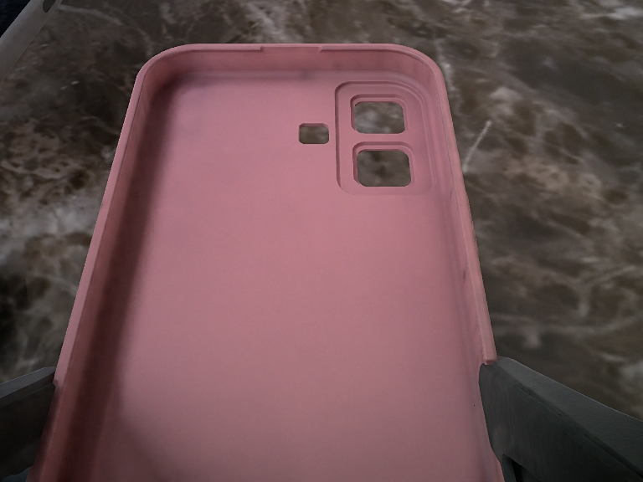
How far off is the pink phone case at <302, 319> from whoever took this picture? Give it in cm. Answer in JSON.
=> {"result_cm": 12.2}
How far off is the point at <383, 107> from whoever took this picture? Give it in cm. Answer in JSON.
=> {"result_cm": 22.1}
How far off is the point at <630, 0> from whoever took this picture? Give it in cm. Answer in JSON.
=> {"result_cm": 26.5}
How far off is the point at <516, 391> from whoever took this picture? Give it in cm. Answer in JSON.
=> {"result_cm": 9.1}
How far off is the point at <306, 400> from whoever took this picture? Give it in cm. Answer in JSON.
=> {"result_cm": 11.2}
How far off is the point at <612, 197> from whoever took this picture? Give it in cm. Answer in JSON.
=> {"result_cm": 19.8}
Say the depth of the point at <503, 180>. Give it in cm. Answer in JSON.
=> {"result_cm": 20.2}
